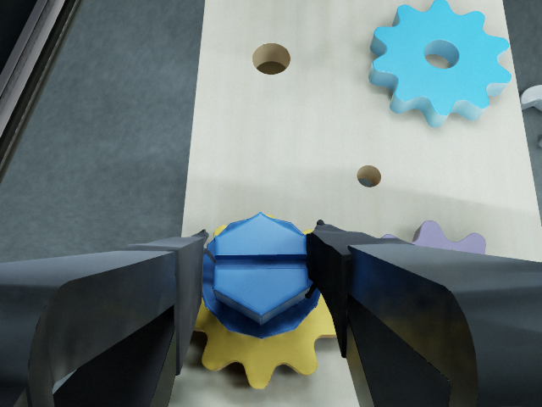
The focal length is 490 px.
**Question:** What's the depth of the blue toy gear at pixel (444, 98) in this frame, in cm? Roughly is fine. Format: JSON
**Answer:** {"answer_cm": 18}

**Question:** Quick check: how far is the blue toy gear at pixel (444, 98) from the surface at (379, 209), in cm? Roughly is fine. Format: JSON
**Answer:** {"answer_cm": 5}

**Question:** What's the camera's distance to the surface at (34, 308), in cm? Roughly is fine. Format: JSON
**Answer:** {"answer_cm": 5}

